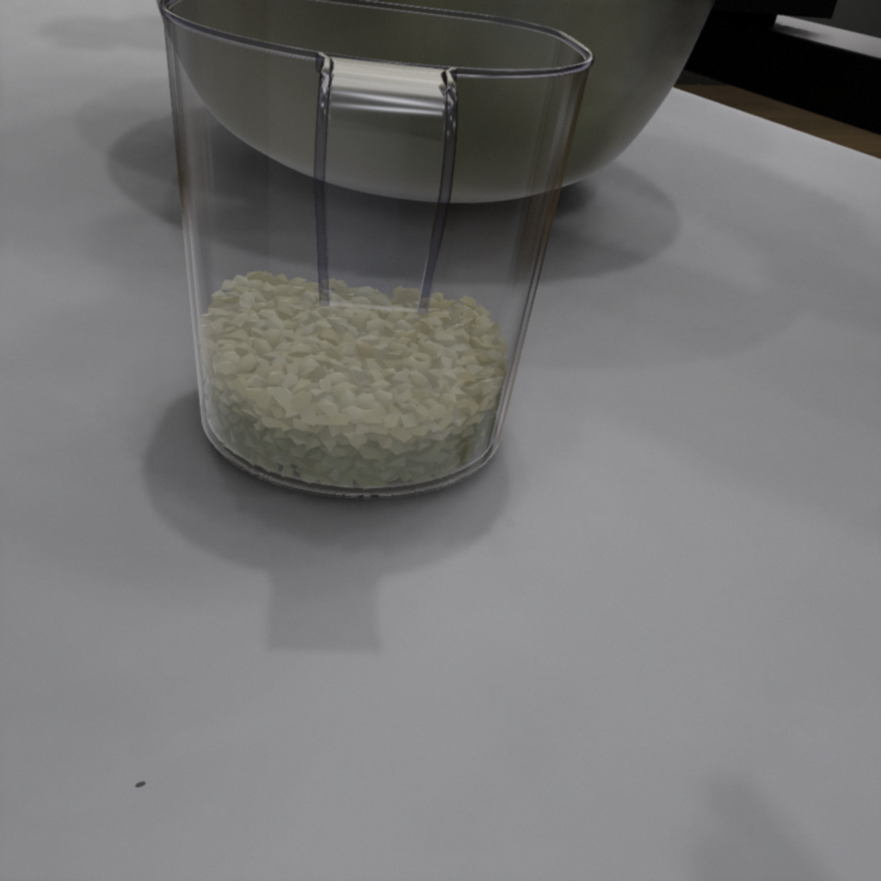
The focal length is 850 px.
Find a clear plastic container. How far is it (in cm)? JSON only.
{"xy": [342, 229], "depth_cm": 10.6}
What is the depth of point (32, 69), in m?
0.41
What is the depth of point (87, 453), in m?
0.16
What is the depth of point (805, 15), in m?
0.71
